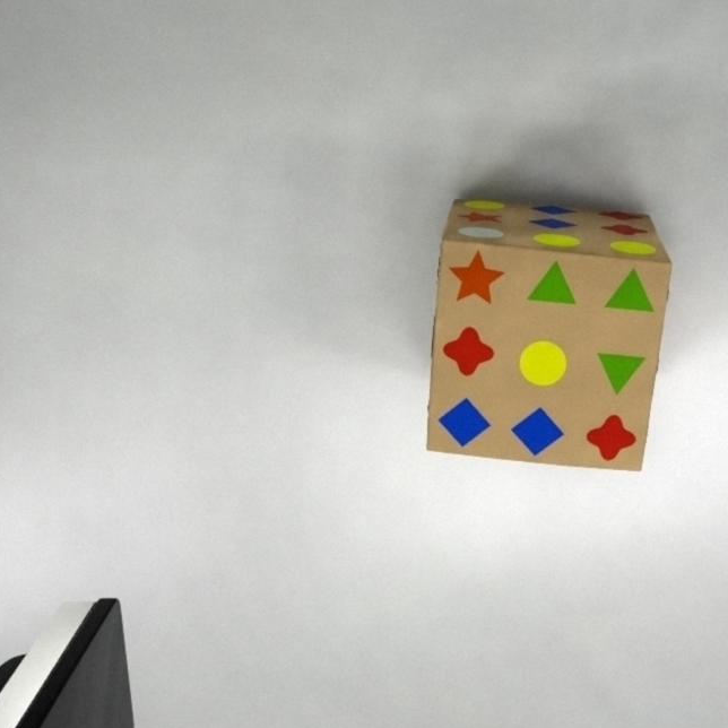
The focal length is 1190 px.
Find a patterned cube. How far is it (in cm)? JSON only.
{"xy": [578, 347], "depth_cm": 27.9}
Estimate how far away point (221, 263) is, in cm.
33.3
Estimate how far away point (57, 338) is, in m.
0.342
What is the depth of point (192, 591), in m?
0.368
